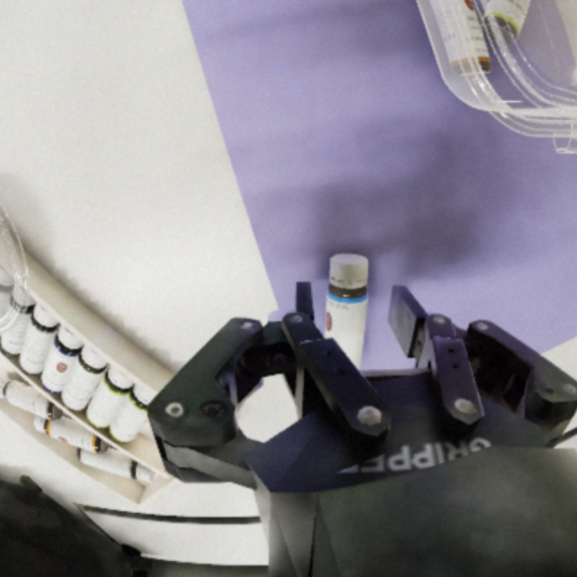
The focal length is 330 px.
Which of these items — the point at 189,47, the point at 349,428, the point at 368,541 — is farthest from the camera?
the point at 189,47

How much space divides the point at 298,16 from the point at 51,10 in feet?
0.57

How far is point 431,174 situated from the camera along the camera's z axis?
17.4cm

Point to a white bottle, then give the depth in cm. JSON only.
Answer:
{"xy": [32, 357], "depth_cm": 20.2}

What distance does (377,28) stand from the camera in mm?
141

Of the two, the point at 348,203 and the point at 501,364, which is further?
the point at 348,203

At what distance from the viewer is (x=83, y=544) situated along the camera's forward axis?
313 millimetres

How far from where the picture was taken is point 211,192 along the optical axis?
18.2cm

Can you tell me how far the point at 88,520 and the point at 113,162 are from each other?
51.4cm

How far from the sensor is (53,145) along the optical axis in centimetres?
16.7

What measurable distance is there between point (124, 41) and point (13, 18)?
119 mm

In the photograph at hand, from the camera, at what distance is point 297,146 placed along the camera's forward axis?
17.0cm

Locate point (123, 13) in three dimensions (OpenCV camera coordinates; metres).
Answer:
(-0.102, -0.167, 0.136)

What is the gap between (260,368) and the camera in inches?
4.79

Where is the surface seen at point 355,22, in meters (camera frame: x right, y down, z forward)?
(0.038, -0.148, 0.141)

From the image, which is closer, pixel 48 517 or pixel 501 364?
pixel 501 364

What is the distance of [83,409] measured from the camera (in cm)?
23.2

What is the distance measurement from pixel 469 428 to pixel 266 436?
0.21 metres
